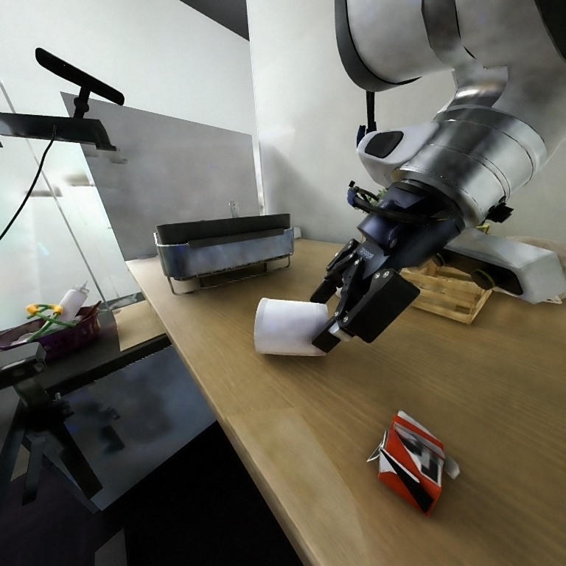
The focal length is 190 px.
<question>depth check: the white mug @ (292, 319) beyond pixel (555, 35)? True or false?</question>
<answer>true</answer>
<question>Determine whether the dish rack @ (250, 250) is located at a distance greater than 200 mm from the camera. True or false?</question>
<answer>true</answer>
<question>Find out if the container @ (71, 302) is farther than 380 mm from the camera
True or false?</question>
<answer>true</answer>
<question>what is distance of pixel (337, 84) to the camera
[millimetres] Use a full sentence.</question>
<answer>The picture puts pixel (337, 84) at a depth of 699 mm.</answer>
